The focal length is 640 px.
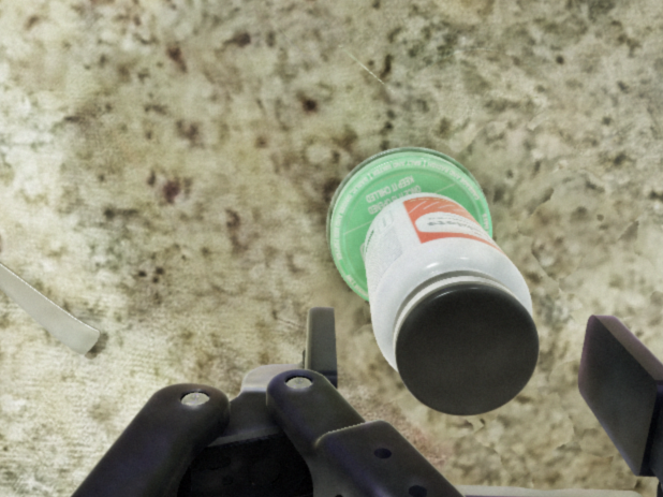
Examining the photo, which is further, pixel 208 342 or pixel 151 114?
pixel 208 342

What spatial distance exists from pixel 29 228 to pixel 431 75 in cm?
19.3

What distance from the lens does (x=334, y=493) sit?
91 mm

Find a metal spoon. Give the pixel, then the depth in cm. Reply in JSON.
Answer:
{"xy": [40, 310], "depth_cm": 29.6}

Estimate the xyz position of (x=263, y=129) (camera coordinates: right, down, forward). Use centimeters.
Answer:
(-3.0, -5.2, 27.8)

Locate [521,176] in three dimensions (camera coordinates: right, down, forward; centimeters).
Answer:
(8.4, -3.2, 28.2)

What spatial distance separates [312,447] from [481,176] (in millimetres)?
207

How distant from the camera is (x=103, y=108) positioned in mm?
276

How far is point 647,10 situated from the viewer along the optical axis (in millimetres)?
262

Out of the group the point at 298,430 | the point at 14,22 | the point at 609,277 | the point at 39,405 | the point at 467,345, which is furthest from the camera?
the point at 39,405

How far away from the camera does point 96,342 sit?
1.007ft

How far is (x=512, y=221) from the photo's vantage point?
0.944 ft

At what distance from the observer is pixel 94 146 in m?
0.281

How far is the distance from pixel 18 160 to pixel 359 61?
0.156 m

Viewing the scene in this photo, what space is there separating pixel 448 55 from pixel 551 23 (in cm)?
4.4

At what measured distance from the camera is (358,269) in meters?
0.279

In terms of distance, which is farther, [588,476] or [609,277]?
[588,476]

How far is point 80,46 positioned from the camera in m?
0.269
